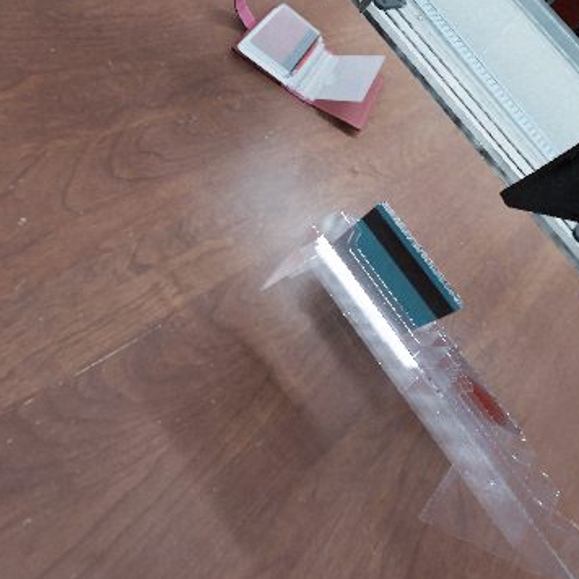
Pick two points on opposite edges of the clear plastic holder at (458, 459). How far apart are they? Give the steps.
True size ~ 20.3 cm
Edges: (299, 240), (545, 578)
Apparent size = sqrt((545 - 299)**2 + (578 - 240)**2) = 418 px
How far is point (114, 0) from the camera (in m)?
0.282
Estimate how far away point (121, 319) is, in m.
0.195
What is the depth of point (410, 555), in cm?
20.5
